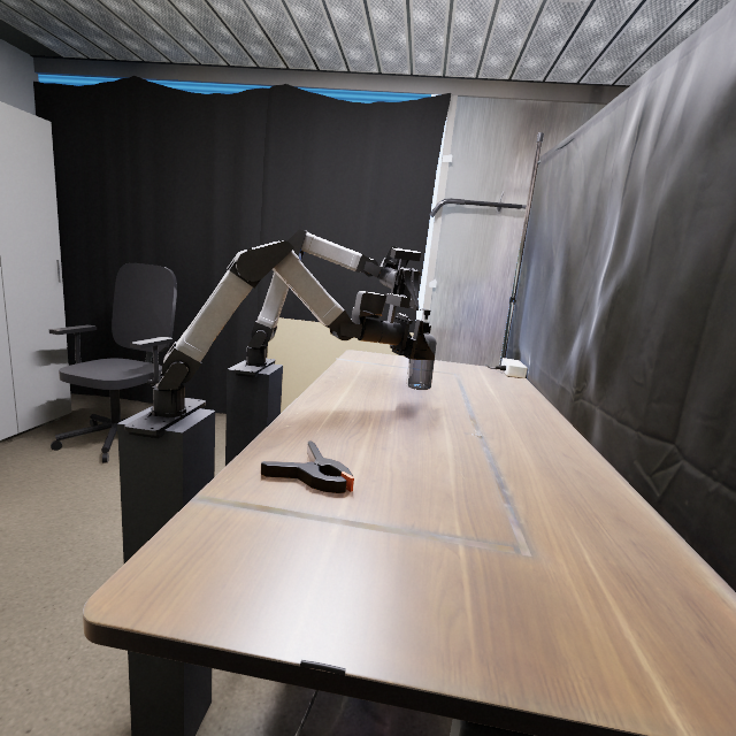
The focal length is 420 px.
Going straight from the big clip at <326, 472> to the soap dispenser at <418, 375> covers 0.46 m.
Of the soap dispenser at <418, 375> and the big clip at <326, 472>, nearest the camera position is the big clip.
Relative to the camera, point <271, 383> sits at a depth of 1.36 m.
The camera depth at point <91, 564> is 1.63 m.
The camera sees point <496, 689> at a depth of 0.37 m.
From the lens, point <526, 27> is about 2.00 m away.
Seen from the camera, point <712, 506> lies at a depth of 0.63 m.
